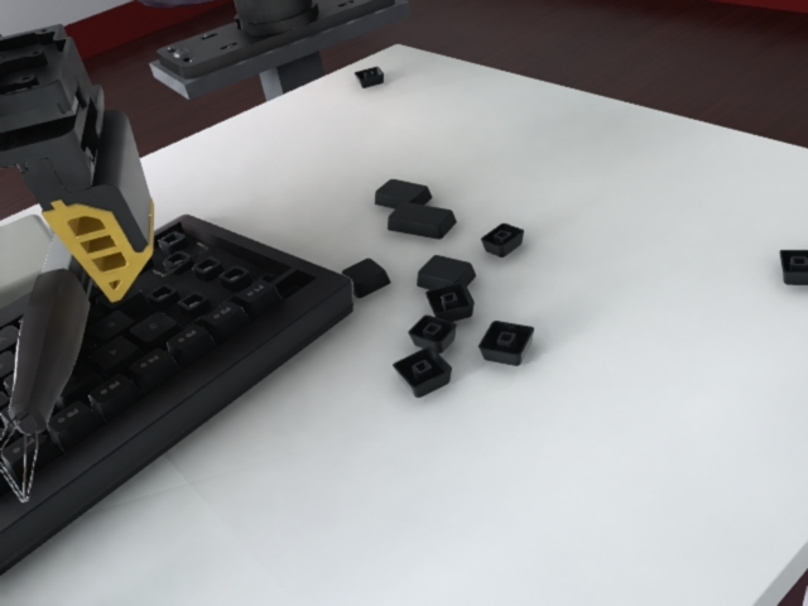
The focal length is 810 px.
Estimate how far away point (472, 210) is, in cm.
41.6
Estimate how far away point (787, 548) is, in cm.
23.7
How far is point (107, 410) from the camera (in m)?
0.304
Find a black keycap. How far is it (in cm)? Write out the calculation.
Position in the image: (431, 366)
Endpoints: (402, 382), (445, 361)
Size in the image = √((445 − 402)² + (382 − 361)²) = 48 px
Real size ≈ 1.8 cm
Depth = focal length × real size / size in the image = 810 × 1.8 / 48 = 30.4 cm
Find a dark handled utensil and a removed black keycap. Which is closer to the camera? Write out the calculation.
Dark handled utensil: pixel (65, 293), depth ≈ 33.0 cm
Removed black keycap: pixel (386, 196), depth ≈ 42.7 cm
Depths: 33.0 < 42.7
Answer: dark handled utensil
